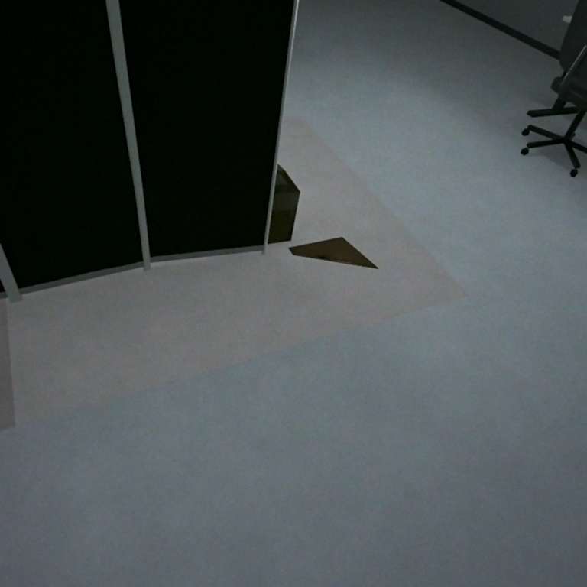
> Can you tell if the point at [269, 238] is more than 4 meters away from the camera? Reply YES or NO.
NO
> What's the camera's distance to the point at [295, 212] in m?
2.2 meters
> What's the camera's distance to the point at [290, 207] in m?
2.2 meters
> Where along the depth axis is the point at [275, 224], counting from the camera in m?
2.2 meters
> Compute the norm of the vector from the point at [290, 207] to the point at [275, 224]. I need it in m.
0.1 meters
